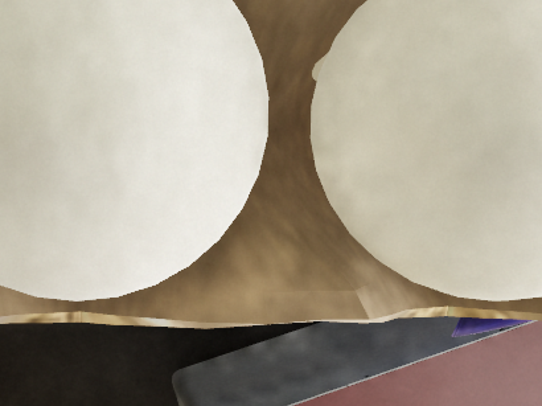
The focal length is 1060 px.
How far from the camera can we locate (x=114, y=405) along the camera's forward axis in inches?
47.43

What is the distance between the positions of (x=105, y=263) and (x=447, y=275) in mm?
39

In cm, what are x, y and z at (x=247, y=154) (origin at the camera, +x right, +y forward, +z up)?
(-0.2, 10.9, 0.5)

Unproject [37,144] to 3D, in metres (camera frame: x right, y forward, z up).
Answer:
(-0.021, 0.096, 0.005)

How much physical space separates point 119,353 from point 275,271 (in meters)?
1.10

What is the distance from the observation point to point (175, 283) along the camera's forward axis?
0.13 metres

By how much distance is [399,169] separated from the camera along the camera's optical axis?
0.367 ft

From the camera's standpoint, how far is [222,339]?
4.021 feet

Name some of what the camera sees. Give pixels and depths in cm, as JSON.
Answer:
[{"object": "egg", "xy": [41, 113], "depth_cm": 9.5}]

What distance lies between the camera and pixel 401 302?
0.14 metres

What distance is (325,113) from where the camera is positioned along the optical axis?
0.404ft

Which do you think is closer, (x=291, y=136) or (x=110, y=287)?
(x=110, y=287)

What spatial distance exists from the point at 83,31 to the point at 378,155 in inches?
1.38

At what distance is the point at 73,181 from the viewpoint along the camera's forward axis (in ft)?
0.32

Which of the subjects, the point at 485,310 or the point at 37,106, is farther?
the point at 485,310

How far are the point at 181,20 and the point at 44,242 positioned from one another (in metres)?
0.03

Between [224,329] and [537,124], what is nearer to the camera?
[537,124]

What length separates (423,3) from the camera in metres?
0.11
